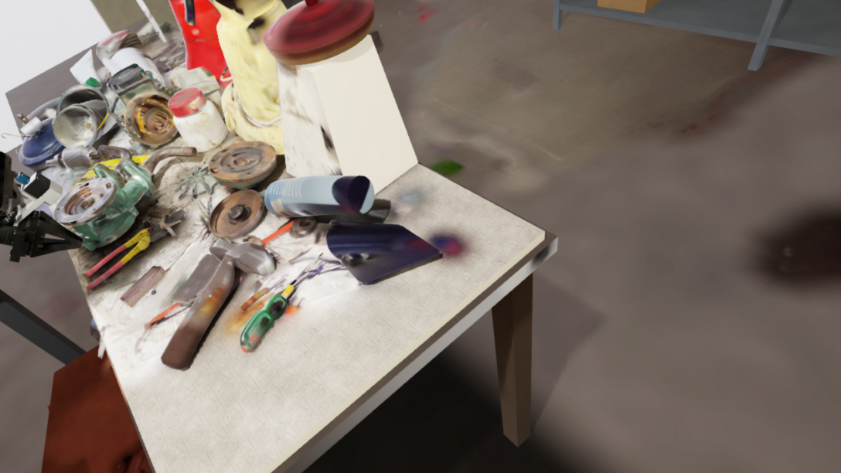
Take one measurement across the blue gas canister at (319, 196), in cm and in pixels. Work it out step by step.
True size ≈ 5.7 cm
Edges: (318, 175), (320, 214)
Apparent size = sqrt((320 - 318)^2 + (214 - 175)^2) = 39 px
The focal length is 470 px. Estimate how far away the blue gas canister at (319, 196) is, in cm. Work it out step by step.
Depth = focal length * true size / apparent size = 470 * 5.7 / 39 = 68.7 cm
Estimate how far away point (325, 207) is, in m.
0.675
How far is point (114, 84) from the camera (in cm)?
97.2
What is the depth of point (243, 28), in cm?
76.8
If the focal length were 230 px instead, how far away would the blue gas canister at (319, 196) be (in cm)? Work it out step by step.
Depth = focal length * true size / apparent size = 230 * 5.7 / 39 = 33.6 cm
